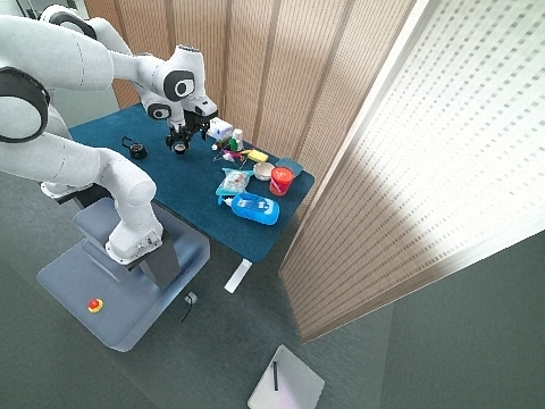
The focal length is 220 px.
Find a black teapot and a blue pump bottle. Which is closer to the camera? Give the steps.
Black teapot: at (140, 151), depth ~ 121.7 cm
Blue pump bottle: at (260, 206), depth ~ 105.3 cm
Comparison: 105.3 < 121.7
Closer: blue pump bottle
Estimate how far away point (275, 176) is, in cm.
112.7
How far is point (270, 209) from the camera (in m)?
1.05
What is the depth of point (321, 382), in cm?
125.1
